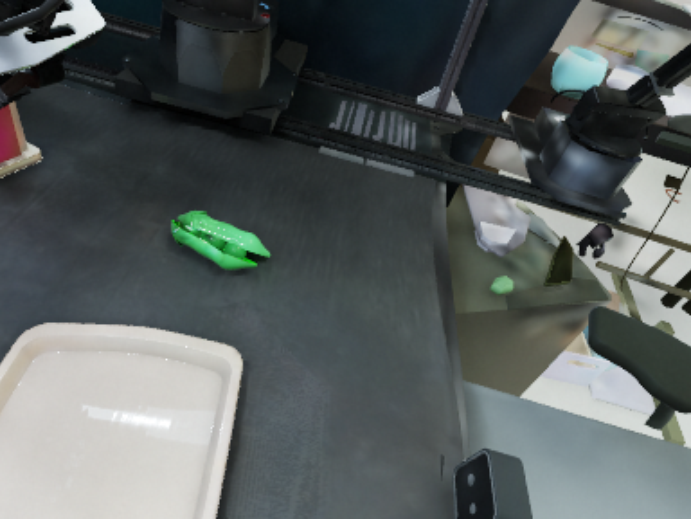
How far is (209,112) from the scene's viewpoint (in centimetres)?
52.7

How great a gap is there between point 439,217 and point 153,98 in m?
0.358

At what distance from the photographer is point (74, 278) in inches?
14.41

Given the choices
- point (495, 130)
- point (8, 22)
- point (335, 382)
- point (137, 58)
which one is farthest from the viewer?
point (495, 130)

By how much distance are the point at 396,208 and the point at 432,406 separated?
0.253 m

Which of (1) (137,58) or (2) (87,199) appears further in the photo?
(1) (137,58)

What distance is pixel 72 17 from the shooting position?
30.4 centimetres

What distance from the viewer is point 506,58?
71.5 centimetres

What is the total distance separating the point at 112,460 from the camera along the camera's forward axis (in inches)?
10.83

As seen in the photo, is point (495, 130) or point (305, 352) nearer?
point (305, 352)

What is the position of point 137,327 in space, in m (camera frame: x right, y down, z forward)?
(-0.151, 0.049, 0.333)

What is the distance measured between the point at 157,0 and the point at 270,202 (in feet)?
1.551

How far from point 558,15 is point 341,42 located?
1.138 feet

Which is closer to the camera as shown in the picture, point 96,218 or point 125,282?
point 125,282

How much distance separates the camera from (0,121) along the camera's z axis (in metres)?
0.401

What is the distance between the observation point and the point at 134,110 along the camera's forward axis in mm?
557

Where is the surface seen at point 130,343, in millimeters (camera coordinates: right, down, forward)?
(-153, 60, 326)

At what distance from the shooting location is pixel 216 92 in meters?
0.550

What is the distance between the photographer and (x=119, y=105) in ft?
1.831

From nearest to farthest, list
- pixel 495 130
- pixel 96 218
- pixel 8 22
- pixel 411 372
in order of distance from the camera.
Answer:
pixel 8 22 → pixel 411 372 → pixel 96 218 → pixel 495 130

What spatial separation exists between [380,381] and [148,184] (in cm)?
30.5

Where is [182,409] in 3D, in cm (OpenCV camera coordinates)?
(-10.9, 10.1, 30.7)

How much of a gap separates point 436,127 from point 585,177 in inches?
9.17
